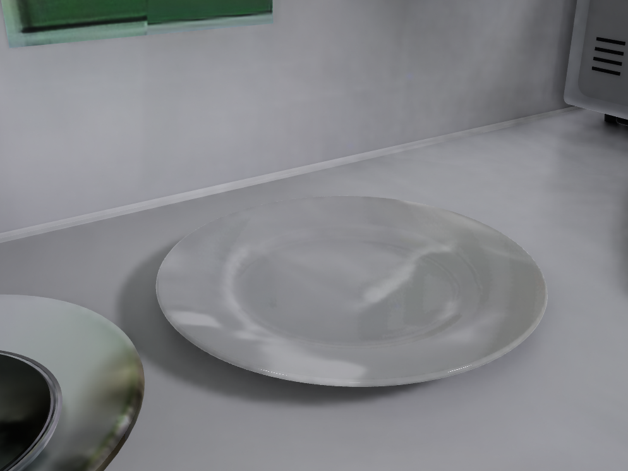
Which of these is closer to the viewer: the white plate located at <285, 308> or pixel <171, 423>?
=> pixel <171, 423>
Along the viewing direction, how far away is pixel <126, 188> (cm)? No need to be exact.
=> 58
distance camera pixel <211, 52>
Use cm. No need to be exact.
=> 58
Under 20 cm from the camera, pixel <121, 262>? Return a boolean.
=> false
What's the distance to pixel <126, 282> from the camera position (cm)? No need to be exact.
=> 48
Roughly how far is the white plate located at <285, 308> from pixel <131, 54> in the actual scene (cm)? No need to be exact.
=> 24
